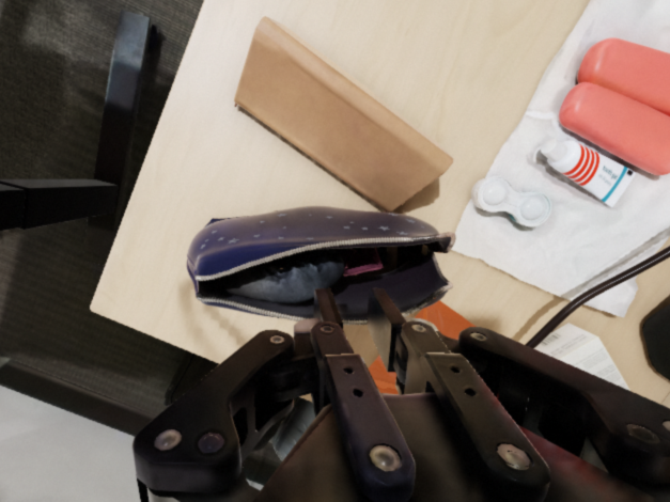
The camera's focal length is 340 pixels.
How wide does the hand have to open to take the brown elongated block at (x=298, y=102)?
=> ~7 cm.
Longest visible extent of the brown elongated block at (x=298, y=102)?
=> ~16 cm.
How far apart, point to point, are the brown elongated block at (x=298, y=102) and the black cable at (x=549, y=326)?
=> ~26 cm.
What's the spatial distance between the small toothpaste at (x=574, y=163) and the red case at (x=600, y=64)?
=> ~8 cm.
